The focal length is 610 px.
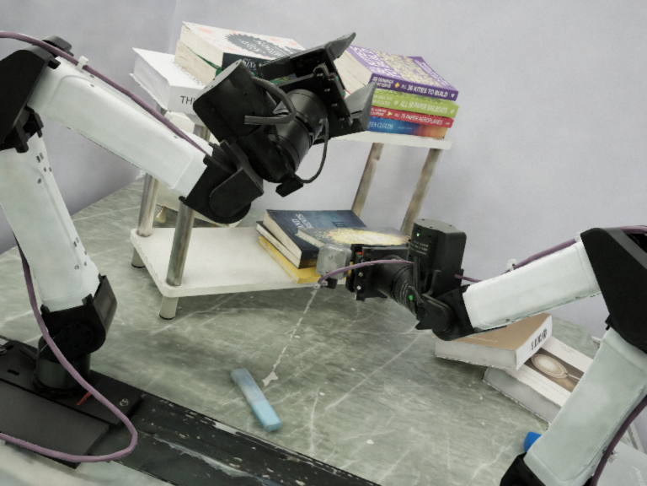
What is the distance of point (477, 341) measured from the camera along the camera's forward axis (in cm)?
105.8

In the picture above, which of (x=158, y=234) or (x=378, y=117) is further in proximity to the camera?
(x=158, y=234)

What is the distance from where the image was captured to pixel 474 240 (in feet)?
4.55

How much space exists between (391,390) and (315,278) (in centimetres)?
23.8

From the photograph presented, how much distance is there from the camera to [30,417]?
2.379 feet

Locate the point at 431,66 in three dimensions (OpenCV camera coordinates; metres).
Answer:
(0.225, -0.367, 1.262)

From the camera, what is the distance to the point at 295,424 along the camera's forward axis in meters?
0.85

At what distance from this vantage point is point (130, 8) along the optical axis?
1215 mm

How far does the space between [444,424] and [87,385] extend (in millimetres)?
541

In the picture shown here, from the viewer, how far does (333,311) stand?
115.1 centimetres

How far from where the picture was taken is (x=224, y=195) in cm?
64.5

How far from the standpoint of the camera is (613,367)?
0.59 meters

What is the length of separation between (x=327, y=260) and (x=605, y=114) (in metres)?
0.73

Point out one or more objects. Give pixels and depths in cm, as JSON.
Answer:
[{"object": "green book", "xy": [401, 104], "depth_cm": 100.7}, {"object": "purple book", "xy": [390, 77], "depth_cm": 98.4}, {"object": "large white book", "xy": [173, 78], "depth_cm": 80.8}, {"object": "red book", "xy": [420, 120], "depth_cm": 104.3}, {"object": "light blue bar", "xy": [263, 414], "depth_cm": 83.4}, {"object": "yellow book", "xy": [305, 275], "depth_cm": 107.8}]

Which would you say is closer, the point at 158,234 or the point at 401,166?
the point at 158,234

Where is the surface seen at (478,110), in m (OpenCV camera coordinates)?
(0.325, -0.277, 1.275)

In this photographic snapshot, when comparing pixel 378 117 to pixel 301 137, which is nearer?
pixel 301 137

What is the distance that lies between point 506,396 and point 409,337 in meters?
0.20
